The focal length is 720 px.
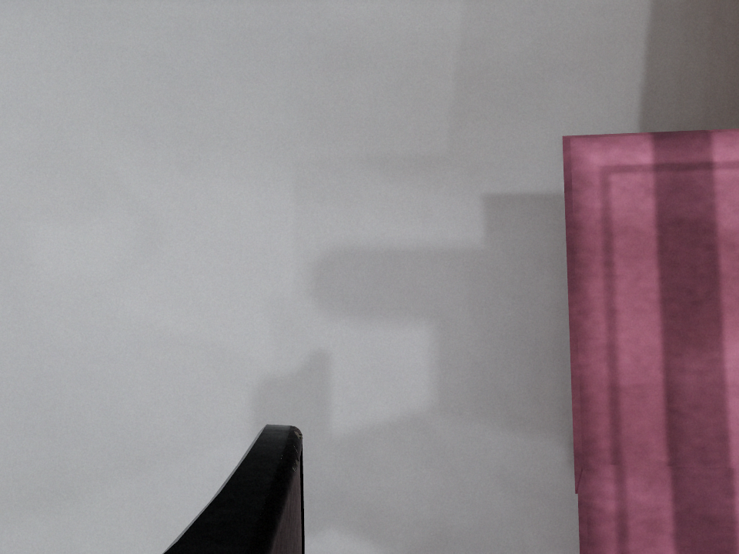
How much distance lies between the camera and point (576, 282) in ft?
0.49

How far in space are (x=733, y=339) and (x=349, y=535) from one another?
15.3 centimetres

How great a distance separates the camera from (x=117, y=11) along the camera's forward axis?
0.28 metres

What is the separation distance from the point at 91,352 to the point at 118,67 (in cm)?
11.0

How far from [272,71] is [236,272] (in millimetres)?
76

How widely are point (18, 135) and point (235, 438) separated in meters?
0.14

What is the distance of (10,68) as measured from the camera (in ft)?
0.91

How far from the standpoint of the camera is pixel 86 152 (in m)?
0.27

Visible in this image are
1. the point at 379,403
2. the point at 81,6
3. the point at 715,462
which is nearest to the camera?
the point at 715,462

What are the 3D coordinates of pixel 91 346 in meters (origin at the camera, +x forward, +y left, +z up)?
(0.264, 0.104, -0.026)

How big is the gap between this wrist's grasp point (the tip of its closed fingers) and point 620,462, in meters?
0.03

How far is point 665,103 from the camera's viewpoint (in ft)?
0.84

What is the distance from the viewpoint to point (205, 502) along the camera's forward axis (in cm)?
25.6

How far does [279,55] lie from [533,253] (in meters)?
0.12

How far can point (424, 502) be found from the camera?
0.823 feet

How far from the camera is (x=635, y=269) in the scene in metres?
0.15

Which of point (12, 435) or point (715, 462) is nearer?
point (715, 462)

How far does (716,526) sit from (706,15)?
7.40 inches

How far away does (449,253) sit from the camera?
0.26 m

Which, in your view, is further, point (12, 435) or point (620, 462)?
point (12, 435)

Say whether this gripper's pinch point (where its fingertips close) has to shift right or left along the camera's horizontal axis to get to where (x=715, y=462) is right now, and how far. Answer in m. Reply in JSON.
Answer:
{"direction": "right", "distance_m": 0.026}

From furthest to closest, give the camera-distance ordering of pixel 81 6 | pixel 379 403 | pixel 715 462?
pixel 81 6, pixel 379 403, pixel 715 462

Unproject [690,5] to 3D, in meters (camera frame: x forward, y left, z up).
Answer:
(0.259, -0.112, 0.095)

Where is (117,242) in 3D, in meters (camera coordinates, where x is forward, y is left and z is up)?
(0.267, 0.095, 0.013)

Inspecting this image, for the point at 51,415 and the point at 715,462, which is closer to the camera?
the point at 715,462

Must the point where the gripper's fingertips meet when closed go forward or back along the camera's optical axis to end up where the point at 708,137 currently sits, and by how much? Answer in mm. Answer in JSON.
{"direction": "forward", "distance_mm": 33}

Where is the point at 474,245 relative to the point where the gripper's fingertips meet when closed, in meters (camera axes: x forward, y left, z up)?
(0.141, 0.003, 0.043)
